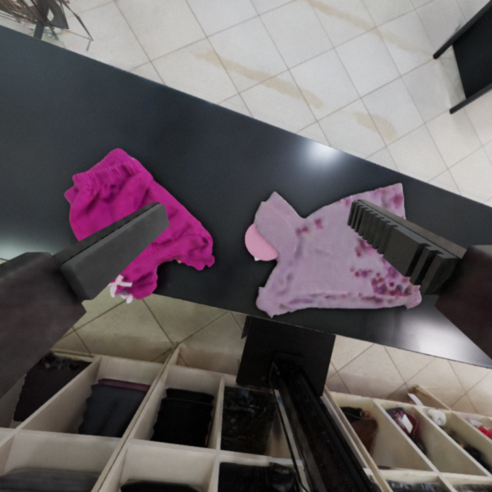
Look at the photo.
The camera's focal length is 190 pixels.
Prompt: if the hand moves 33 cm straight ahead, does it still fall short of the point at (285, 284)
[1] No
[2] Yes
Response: [1]

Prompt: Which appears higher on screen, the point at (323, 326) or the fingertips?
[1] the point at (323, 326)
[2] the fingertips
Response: [2]

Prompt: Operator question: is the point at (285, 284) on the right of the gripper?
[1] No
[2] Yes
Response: [2]

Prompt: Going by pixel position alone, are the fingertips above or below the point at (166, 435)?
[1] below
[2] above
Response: [2]

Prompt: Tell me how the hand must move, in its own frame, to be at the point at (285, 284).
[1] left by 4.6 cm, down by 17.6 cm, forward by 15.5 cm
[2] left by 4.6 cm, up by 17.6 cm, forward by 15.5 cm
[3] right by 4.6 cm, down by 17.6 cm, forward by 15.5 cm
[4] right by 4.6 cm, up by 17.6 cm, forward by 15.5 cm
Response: [3]

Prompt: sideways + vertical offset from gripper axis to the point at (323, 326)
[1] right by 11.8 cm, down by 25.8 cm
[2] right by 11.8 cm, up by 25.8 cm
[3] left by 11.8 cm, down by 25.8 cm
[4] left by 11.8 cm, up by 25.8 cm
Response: [1]

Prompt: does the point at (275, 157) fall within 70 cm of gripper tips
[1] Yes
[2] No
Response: [1]

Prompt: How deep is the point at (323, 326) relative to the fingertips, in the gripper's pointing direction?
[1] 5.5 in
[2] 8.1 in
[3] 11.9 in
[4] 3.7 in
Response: [1]

